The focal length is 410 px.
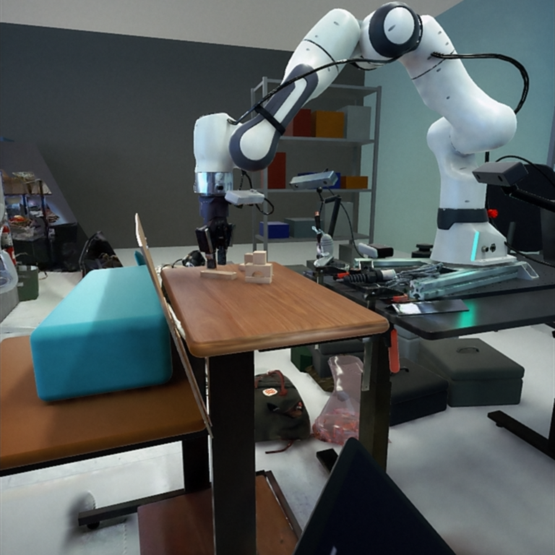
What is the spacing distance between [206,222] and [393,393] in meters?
1.134

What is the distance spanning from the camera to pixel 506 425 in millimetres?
1636

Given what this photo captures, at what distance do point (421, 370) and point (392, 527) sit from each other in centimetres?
169.9

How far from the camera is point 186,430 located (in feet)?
2.126

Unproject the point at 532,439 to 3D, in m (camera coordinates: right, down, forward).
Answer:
(0.958, 0.610, 1.536)

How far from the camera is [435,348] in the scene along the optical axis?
6.659 feet

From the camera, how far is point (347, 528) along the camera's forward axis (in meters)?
0.272

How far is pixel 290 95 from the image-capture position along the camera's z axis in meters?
0.856

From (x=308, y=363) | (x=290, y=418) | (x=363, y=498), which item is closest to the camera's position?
(x=363, y=498)

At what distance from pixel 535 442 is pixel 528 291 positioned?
82.2cm

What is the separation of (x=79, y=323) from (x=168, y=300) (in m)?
1.402

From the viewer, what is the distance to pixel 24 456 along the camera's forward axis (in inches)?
22.55

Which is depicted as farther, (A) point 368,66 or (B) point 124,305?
(A) point 368,66

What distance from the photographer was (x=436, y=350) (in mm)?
2003

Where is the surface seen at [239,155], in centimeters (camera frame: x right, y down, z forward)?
(-7.9, -25.5, 85.0)

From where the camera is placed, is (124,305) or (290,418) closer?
(124,305)

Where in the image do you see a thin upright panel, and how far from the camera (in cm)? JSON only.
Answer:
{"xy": [151, 274], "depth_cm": 52.7}

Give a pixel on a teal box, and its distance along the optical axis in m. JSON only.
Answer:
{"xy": [97, 314], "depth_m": 0.736}

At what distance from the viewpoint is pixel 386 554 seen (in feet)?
0.917
